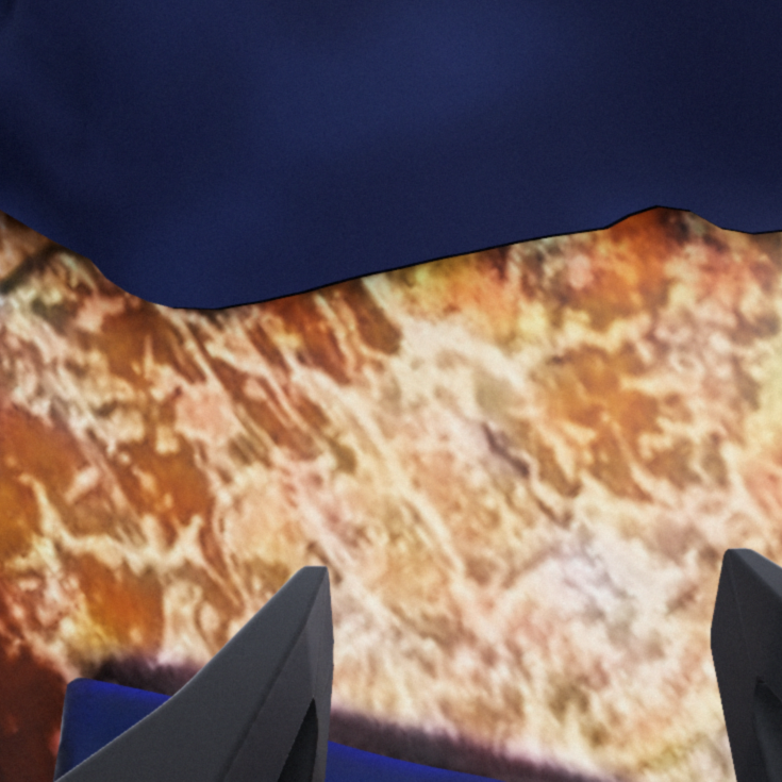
The lateral correction needed for the spot at (581, 365) is to the right.
The approach depth from the fingertips to the spot at (581, 365) is about 13.4 cm.
